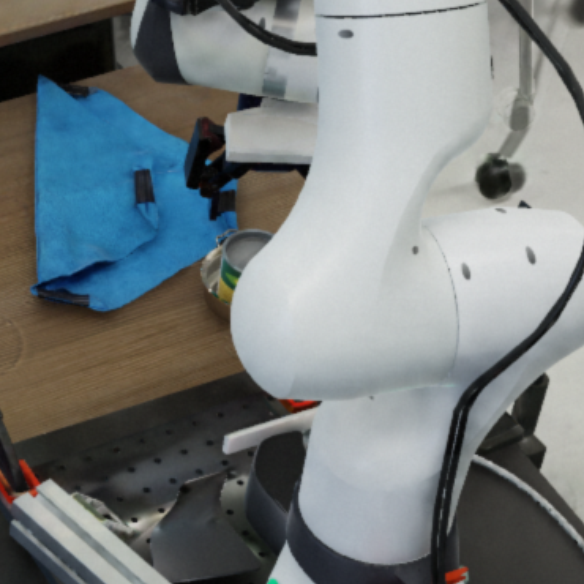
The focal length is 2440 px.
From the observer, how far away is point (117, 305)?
2.251 metres

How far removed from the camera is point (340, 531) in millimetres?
1672

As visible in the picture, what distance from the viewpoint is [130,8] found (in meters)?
2.400

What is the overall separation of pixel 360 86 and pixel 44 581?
0.575m

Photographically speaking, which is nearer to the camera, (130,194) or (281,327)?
(281,327)

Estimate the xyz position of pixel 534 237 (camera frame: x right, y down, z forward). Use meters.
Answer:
(0.156, -0.035, 1.578)

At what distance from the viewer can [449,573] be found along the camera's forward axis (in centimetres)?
169.6

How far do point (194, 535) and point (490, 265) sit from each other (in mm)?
454

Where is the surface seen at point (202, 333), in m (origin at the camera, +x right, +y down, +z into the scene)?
(-0.082, 0.038, 2.241)

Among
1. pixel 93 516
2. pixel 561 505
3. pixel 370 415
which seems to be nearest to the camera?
pixel 370 415

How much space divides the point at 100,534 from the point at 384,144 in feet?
1.638

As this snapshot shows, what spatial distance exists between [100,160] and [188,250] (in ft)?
0.491

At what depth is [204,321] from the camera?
2254 millimetres

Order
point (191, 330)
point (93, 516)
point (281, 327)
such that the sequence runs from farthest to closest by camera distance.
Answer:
point (191, 330) → point (93, 516) → point (281, 327)

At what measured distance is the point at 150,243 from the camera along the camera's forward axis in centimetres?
232.2

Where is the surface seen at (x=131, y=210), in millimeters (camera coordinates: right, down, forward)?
(-154, -78, 2347)

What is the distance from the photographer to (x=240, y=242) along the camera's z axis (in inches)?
89.13

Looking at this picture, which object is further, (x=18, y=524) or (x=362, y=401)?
(x=18, y=524)

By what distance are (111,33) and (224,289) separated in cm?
62.8

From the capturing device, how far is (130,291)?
7.438 ft

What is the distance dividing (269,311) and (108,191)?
0.861 metres

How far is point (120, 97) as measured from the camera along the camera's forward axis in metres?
2.489
